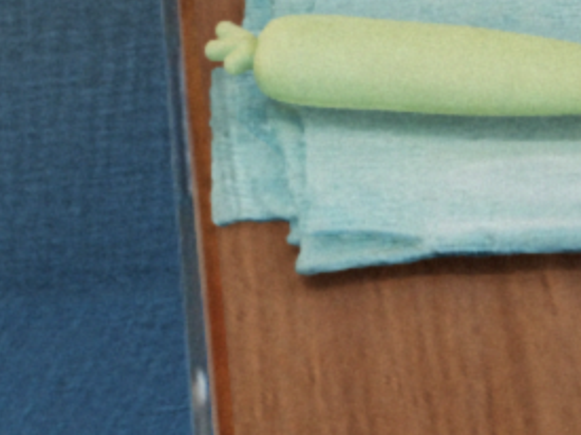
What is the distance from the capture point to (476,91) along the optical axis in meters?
0.61

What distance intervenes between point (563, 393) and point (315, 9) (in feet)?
0.39

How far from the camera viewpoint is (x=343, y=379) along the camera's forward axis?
1.884 feet

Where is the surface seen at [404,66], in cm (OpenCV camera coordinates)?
(2.4, -3.2, 60.9)

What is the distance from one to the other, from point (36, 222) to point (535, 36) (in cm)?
28.2

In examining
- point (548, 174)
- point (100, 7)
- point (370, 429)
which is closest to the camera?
point (370, 429)

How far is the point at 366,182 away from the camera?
0.60 metres

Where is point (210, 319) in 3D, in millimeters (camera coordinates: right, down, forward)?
(-16, 21, 589)

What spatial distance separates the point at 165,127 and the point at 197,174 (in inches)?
9.03

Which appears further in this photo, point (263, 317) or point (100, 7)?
point (100, 7)

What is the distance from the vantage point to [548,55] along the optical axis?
61.1cm

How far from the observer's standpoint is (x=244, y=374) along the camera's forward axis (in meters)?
0.58

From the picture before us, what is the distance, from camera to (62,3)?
2.704 ft

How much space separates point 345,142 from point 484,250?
0.04 m

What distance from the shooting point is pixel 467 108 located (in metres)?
0.61

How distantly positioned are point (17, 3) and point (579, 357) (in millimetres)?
295

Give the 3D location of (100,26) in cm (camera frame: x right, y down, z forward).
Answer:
(-5.5, -5.5, 82.9)

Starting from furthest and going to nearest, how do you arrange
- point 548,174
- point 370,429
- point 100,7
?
point 100,7 > point 548,174 > point 370,429

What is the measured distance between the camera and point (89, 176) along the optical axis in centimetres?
85.6

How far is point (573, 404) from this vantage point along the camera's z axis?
56.8cm

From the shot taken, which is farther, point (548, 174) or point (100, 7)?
point (100, 7)

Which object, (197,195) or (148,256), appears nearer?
(197,195)

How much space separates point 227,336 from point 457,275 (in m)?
0.05
